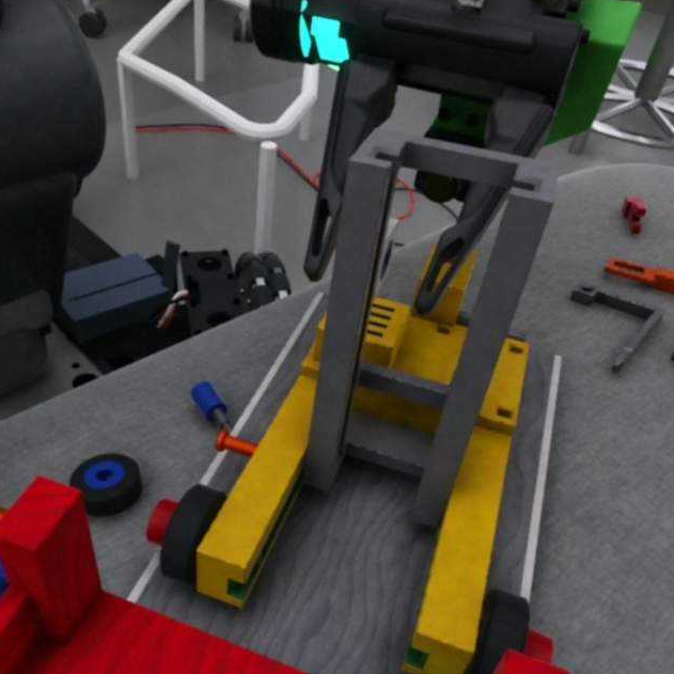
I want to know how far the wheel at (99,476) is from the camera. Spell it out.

two hundred forty-nine millimetres

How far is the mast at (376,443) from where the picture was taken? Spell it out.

two hundred forty-five millimetres

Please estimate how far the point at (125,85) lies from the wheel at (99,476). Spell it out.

one thousand twenty-seven millimetres

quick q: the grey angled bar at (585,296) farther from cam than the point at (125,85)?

no

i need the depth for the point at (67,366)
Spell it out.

six hundred thirty millimetres

